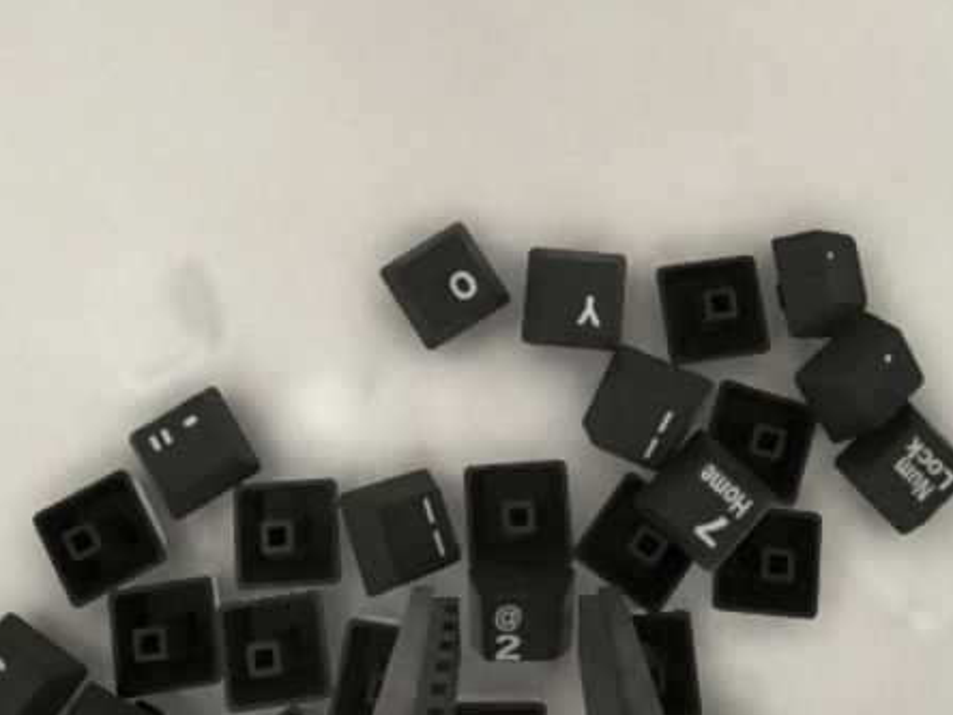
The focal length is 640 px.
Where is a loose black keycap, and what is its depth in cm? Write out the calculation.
Pixel: (713, 482)
Edges: (665, 465), (744, 536)
Span in pixels = √((744 - 665)² + (536 - 465)²) = 106 px
True span ≈ 1.7 cm
Distance = focal length · true span / span in pixels = 640 · 1.7 / 106 = 10.3 cm
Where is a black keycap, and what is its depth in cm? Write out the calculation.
Pixel: (520, 595)
Edges: (468, 613), (572, 613)
Span in pixels = 572 - 468 = 104 px
True span ≈ 1.8 cm
Distance = focal length · true span / span in pixels = 640 · 1.8 / 104 = 11.1 cm
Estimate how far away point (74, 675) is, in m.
0.111
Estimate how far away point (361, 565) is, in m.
0.108
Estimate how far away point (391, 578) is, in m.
0.105
